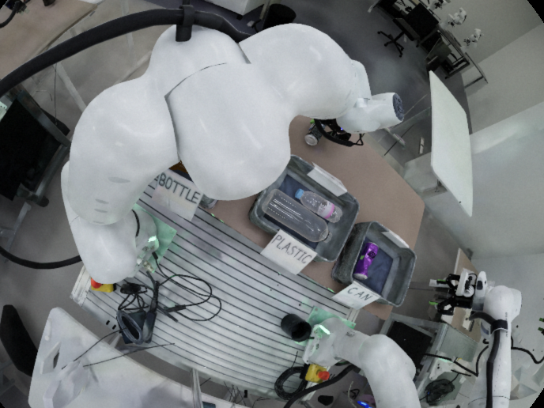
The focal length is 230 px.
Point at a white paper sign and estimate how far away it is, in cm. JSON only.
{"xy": [355, 298], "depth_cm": 65.8}
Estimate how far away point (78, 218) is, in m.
0.294
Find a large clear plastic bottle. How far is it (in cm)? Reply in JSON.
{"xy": [296, 218], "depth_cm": 62.9}
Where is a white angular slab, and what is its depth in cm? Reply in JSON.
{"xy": [79, 379], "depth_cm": 32.9}
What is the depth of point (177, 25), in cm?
15.8
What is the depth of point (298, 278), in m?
0.828
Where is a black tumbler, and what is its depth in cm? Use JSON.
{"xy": [287, 324], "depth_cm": 72.8}
